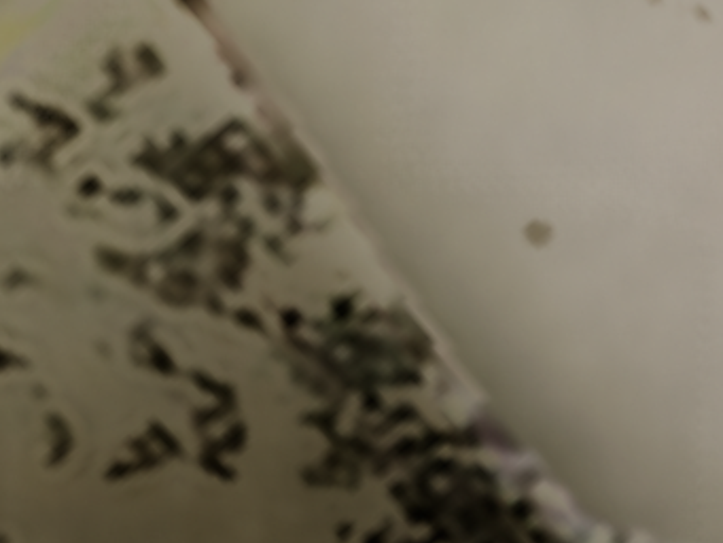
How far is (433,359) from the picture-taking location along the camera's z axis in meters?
0.185

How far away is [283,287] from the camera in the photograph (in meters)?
0.182

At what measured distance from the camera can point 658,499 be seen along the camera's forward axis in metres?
0.190

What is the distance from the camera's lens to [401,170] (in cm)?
18.0

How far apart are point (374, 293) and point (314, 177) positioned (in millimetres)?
12

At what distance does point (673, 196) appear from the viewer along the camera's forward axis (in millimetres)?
183

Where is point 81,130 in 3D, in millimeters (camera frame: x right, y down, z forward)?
(-25, -13, 176)

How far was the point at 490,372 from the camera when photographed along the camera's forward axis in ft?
0.609

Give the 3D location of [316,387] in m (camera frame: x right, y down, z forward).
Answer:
(-0.004, 0.011, 0.185)

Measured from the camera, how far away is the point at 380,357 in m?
0.184

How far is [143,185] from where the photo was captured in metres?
0.178

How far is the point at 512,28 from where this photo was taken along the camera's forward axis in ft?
0.582

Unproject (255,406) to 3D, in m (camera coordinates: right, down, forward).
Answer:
(-0.010, 0.013, 0.185)
